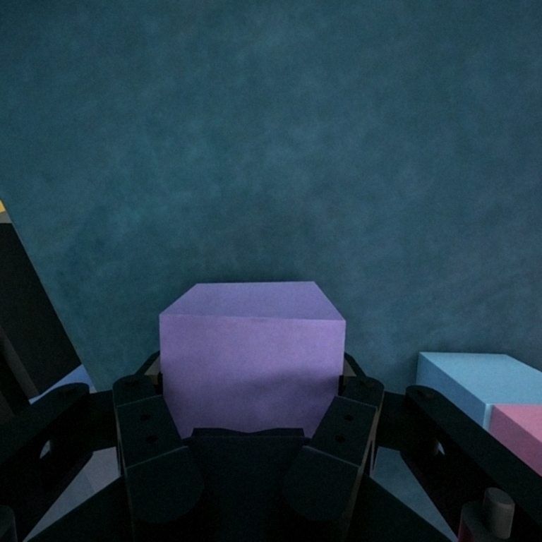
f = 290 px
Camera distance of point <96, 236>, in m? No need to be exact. Point <96, 236> sits about 0.20 meters away.
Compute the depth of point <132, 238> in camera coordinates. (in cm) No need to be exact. Around 20 centimeters.
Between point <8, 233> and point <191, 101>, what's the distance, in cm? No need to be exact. Approximately 20 centimeters.
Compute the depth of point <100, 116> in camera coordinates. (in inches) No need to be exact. Roughly 8 inches.
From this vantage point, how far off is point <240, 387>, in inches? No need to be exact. 4 inches or so.
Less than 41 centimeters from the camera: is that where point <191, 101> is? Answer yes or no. yes
